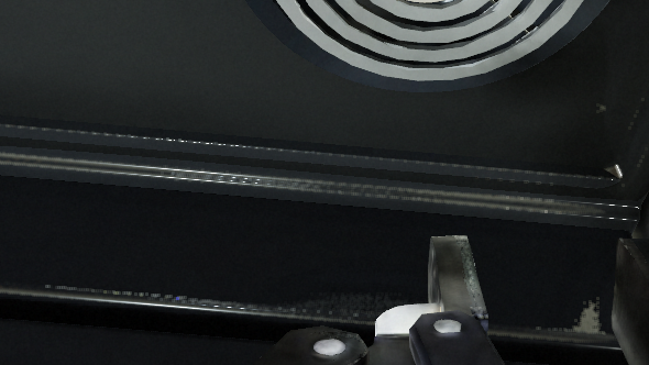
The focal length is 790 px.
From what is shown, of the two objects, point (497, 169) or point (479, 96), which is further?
point (497, 169)

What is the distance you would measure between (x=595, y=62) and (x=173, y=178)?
0.788ft

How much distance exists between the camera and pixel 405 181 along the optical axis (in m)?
0.45

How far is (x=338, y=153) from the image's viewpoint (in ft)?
1.45

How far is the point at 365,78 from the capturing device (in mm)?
403

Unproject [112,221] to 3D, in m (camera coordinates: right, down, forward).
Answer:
(-0.118, 0.022, 0.448)

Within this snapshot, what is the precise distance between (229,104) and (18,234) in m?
0.14

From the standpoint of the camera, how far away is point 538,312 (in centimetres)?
41.8

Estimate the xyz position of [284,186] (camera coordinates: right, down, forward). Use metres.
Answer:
(-0.023, 0.002, 0.457)

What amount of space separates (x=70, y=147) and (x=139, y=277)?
0.09m

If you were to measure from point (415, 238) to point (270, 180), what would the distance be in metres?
0.09

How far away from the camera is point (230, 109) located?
1.422 feet

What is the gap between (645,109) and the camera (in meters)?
0.41

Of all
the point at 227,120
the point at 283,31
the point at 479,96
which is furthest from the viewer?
the point at 227,120

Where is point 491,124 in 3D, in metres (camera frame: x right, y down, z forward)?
(0.090, -0.031, 0.425)

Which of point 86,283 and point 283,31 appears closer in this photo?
point 283,31

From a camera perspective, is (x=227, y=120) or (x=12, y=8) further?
(x=227, y=120)

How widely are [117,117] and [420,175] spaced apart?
0.569 feet

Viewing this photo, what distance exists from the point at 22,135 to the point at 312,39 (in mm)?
186

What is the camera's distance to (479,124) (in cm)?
42.6

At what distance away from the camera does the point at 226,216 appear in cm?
45.4

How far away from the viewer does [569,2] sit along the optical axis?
13.67 inches

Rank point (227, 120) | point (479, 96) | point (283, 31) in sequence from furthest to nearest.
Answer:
point (227, 120) → point (479, 96) → point (283, 31)
